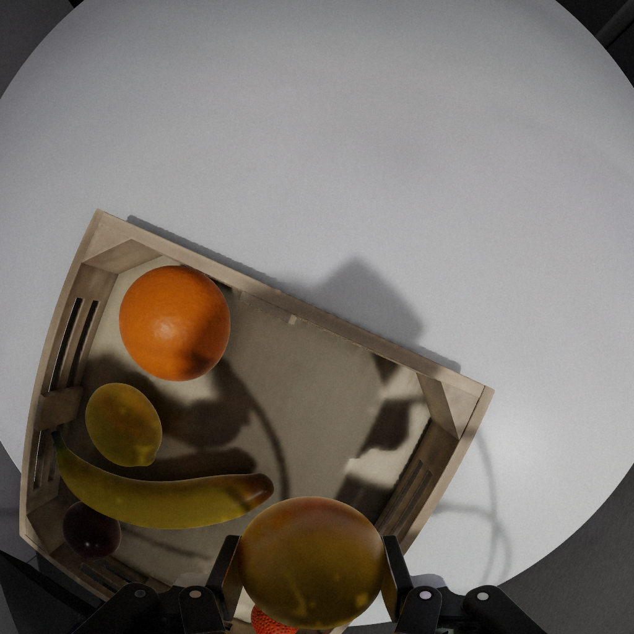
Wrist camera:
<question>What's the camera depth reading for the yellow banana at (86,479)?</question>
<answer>18 cm</answer>
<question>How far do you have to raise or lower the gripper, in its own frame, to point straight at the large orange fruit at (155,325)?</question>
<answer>up by 10 cm</answer>
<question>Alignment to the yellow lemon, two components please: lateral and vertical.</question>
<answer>left by 12 cm, then up by 5 cm</answer>
